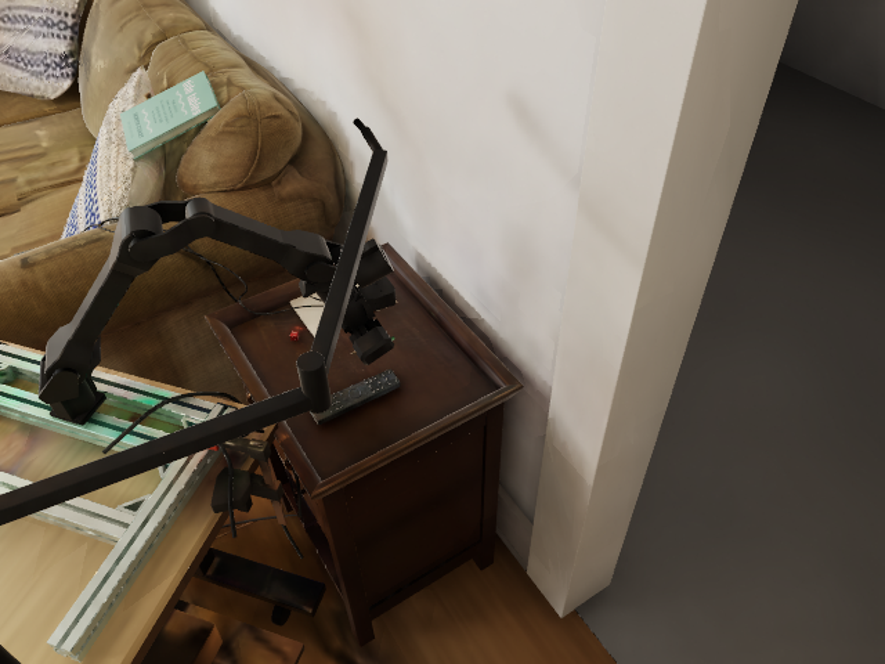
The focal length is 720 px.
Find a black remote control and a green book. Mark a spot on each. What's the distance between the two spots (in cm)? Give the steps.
Black remote control: pixel (351, 394), depth ≈ 132.5 cm
Green book: pixel (152, 121), depth ≈ 173.5 cm
Difference across the image ≈ 81.7 cm
Depth difference = 173.5 - 132.5 = 41.0 cm
Distance = √(difference across the image² + depth difference²) = √(81.7² + 41.0²) = 91.4 cm
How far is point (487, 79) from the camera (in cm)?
111.8
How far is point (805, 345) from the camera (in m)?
2.314
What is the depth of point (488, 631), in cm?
169.8
